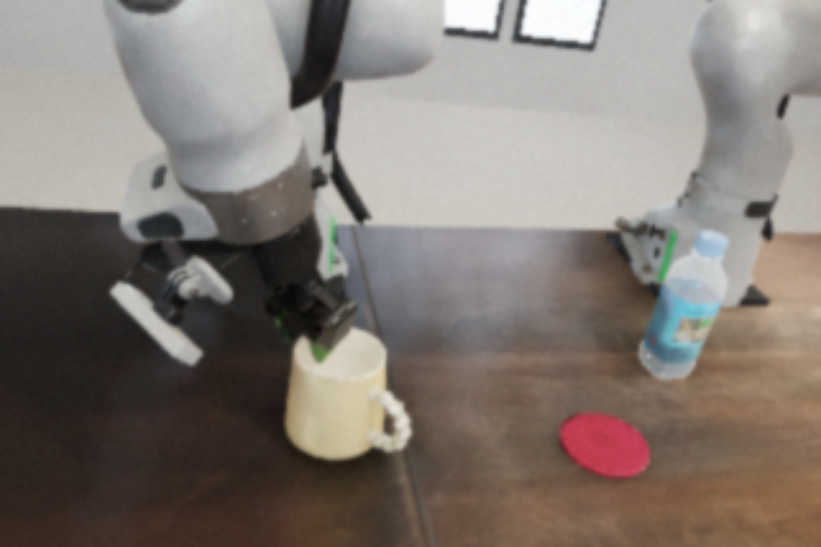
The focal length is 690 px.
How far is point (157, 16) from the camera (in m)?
0.346
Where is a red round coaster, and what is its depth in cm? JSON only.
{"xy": [609, 440], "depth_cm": 69.6}
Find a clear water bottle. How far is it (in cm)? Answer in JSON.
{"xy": [691, 300], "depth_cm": 74.0}
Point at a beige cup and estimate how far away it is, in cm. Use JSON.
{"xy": [328, 425], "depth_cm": 59.9}
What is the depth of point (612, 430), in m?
0.711
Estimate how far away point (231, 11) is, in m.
0.358
